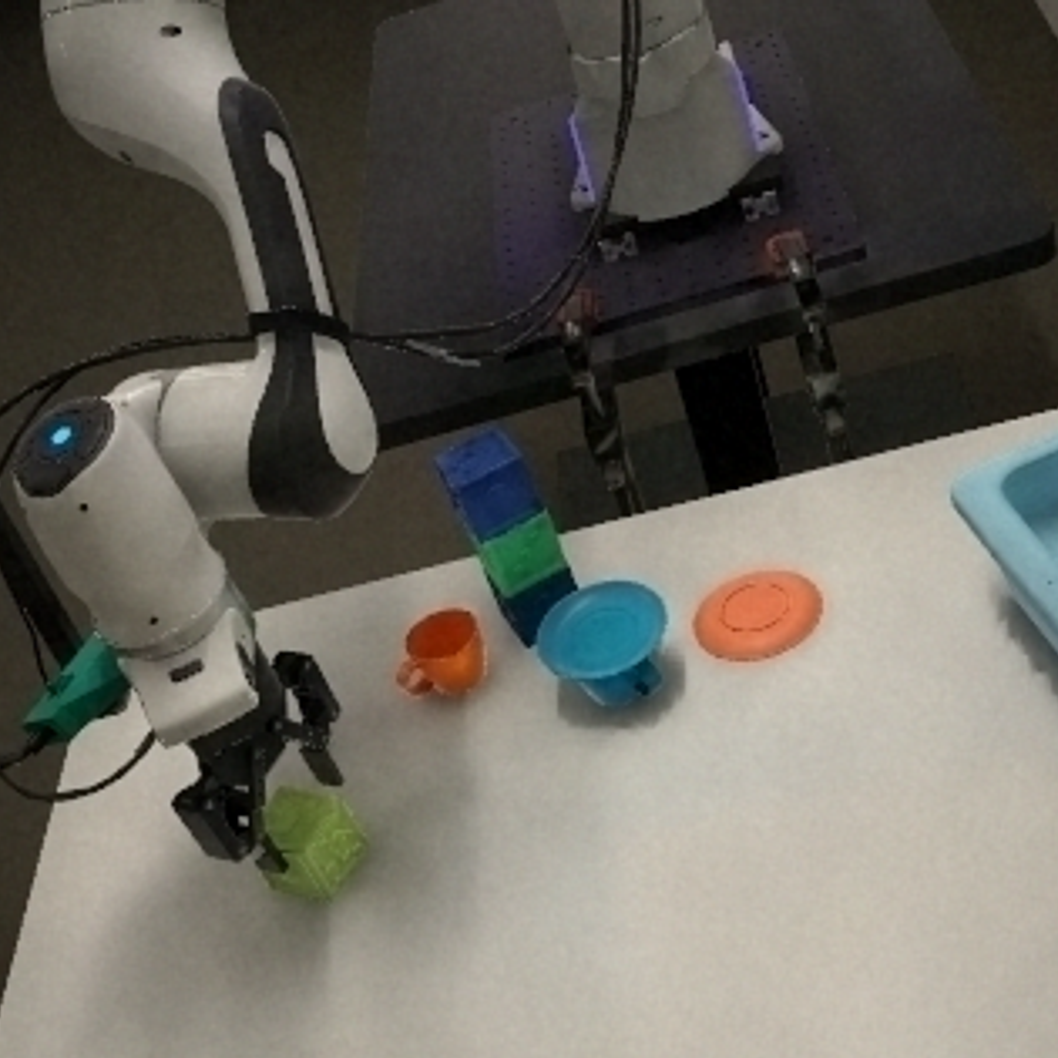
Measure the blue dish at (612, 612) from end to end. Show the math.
Actual size ≈ 9.6 cm
Endpoints: (538, 631), (665, 631)
Size in pixels = 665 - 538 = 127 px
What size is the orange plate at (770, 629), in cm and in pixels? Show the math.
Actual size ≈ 9.3 cm
Endpoints: (695, 616), (819, 616)
Size in pixels = 819 - 695 = 124 px
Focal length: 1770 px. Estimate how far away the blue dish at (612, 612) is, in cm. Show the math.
Depth = focal length × actual size / size in pixels = 1770 × 9.6 / 127 = 133.8 cm
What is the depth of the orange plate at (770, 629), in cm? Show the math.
Depth = focal length × actual size / size in pixels = 1770 × 9.3 / 124 = 132.8 cm
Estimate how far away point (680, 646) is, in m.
1.31
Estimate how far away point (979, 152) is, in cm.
148.8
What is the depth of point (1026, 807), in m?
1.11
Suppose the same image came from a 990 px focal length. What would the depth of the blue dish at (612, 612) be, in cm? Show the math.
Depth = focal length × actual size / size in pixels = 990 × 9.6 / 127 = 74.8 cm
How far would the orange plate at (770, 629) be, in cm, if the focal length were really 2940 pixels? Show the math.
Depth = focal length × actual size / size in pixels = 2940 × 9.3 / 124 = 220.5 cm
